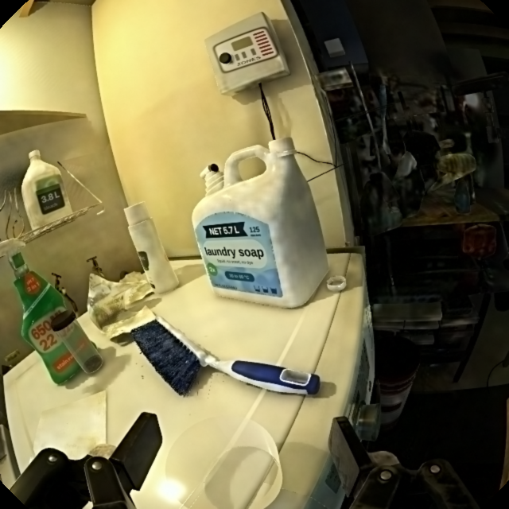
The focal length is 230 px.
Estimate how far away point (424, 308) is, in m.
0.773
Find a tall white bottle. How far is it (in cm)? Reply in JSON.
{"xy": [147, 241], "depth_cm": 51.4}
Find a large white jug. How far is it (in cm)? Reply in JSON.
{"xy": [266, 227], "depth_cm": 32.4}
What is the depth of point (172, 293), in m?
0.533
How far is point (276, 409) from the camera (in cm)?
20.1
